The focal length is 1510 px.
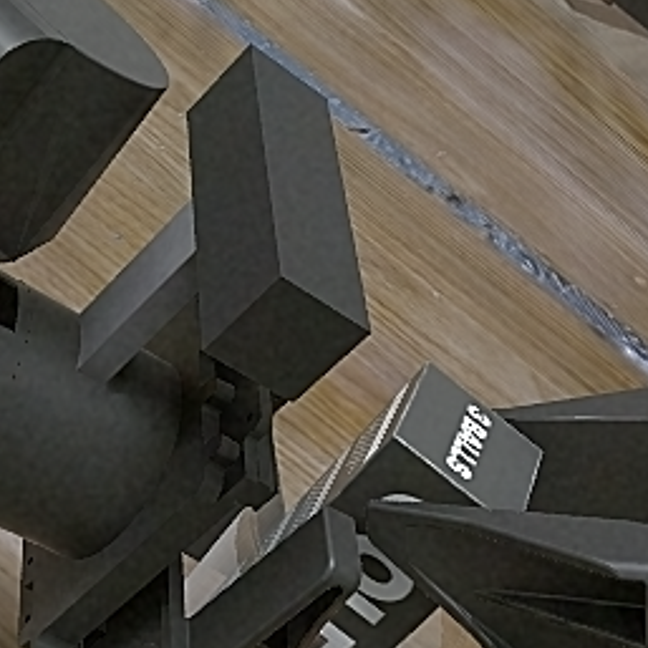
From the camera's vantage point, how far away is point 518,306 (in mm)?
742

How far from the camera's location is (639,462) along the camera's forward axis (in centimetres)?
42.2

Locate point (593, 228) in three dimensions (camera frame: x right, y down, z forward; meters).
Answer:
(0.149, -0.053, 0.834)

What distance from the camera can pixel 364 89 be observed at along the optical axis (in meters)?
0.812

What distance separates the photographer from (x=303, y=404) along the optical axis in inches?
24.13

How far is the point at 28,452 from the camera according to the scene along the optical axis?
353 millimetres

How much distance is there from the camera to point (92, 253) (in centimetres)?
61.3

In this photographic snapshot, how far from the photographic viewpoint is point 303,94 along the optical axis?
14.70 inches

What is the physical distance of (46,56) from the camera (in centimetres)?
30.3

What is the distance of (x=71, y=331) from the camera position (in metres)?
0.366
